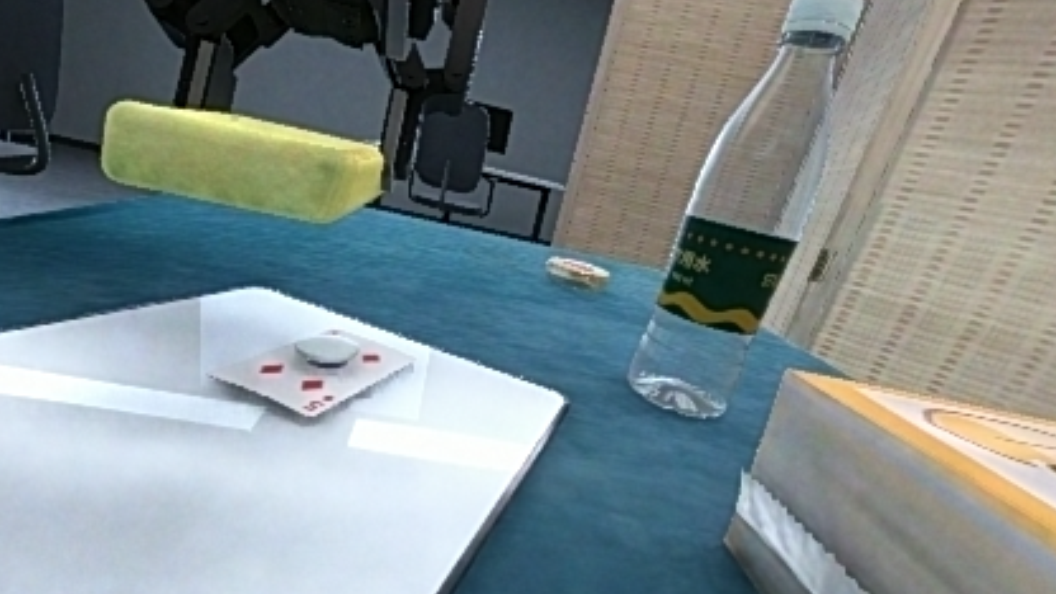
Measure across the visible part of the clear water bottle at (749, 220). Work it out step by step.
True size ≈ 6.0 cm
Edges: (690, 198), (799, 240)
Size in the image = √((799 − 690)² + (240 − 198)²) = 117 px
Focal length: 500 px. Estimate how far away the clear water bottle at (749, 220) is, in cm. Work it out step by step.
Depth = focal length × true size / size in the image = 500 × 6.0 / 117 = 25.6 cm
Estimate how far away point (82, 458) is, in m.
0.153
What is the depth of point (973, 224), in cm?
63.0
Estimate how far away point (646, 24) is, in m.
1.127
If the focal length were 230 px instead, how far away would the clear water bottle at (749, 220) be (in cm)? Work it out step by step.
Depth = focal length × true size / size in the image = 230 × 6.0 / 117 = 11.8 cm
